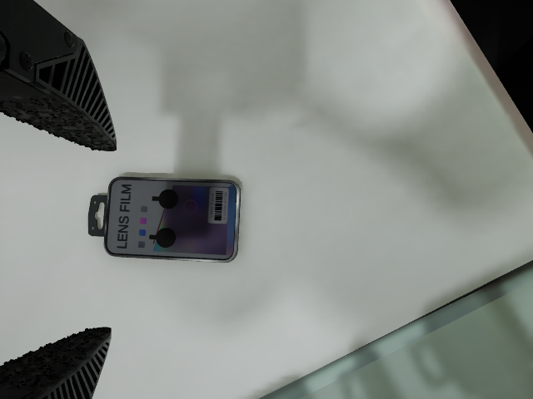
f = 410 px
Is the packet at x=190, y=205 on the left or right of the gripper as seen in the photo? Right, that's it.
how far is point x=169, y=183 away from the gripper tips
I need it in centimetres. 8.7 centimetres.
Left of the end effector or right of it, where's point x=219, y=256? It's right for point x=219, y=256.
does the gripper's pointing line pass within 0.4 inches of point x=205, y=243 No.
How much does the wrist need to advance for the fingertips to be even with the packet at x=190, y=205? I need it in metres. 0.079 metres forward.
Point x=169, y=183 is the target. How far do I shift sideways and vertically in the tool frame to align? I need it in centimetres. In the end effector's frame, pointing the fingers straight at point x=169, y=183 calls for a shift of 0.2 centimetres left and 3.6 centimetres up.
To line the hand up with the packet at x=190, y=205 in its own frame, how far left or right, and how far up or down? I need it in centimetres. It's 1.3 centimetres right and 2.1 centimetres up in the gripper's frame.
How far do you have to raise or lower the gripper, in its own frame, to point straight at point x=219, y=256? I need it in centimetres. The gripper's vertical error to point x=219, y=256, expressed in its own frame, is 1.3 centimetres down.
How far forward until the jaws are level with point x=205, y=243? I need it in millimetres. Still 79 millimetres.
